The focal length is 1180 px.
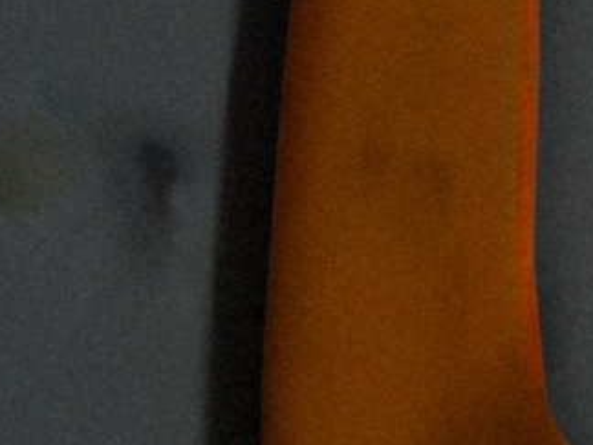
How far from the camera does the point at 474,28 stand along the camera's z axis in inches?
5.71

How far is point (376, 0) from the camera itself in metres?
0.147

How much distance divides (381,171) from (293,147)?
1.1 cm

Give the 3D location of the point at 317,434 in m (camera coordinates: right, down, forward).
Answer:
(0.003, 0.026, 0.143)

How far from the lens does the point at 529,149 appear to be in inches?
5.72

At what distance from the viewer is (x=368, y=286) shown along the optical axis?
5.67 inches

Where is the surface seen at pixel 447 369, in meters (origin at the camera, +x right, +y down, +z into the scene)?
(0.018, 0.018, 0.142)

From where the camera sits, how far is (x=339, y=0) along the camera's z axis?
0.484 feet

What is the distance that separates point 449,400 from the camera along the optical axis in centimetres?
14.1

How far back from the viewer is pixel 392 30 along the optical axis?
0.480ft

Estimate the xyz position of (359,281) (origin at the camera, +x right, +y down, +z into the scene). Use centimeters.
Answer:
(0.8, 0.7, 14.4)

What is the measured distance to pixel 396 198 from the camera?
0.474 feet

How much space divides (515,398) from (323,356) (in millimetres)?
24

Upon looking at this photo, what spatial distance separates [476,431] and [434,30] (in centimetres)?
4.9

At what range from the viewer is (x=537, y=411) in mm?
141
